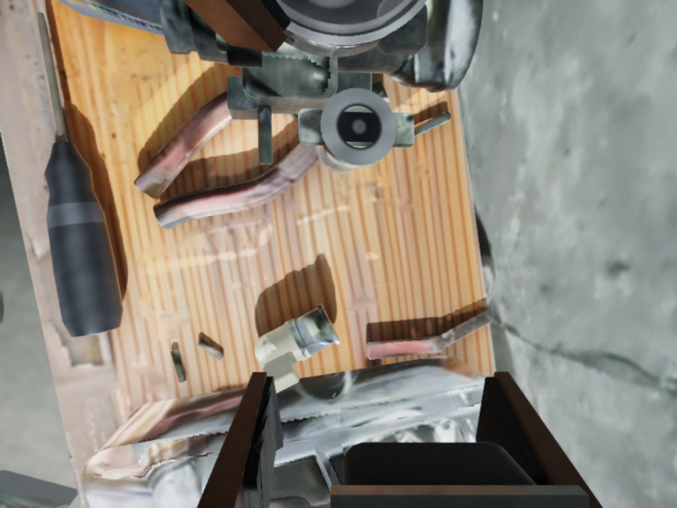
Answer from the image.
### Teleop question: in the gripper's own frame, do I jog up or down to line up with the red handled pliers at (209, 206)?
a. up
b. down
a. up

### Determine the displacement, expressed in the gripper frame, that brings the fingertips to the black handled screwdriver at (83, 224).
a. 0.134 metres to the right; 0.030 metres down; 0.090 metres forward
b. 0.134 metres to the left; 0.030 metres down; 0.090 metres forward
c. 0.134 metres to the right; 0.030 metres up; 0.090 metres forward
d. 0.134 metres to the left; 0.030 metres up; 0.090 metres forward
d. 0.134 metres to the left; 0.030 metres up; 0.090 metres forward

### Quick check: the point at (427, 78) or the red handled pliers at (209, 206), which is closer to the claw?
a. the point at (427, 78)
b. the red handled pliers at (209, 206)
a. the point at (427, 78)

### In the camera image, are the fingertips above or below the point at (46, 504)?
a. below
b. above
b. above

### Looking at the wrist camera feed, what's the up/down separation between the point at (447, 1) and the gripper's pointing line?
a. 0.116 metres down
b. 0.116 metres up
b. 0.116 metres up

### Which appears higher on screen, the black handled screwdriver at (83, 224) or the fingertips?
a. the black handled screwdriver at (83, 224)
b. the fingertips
a. the black handled screwdriver at (83, 224)

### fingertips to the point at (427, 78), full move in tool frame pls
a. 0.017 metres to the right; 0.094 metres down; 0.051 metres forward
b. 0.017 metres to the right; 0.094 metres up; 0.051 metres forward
b. 0.017 metres to the right; 0.094 metres up; 0.051 metres forward

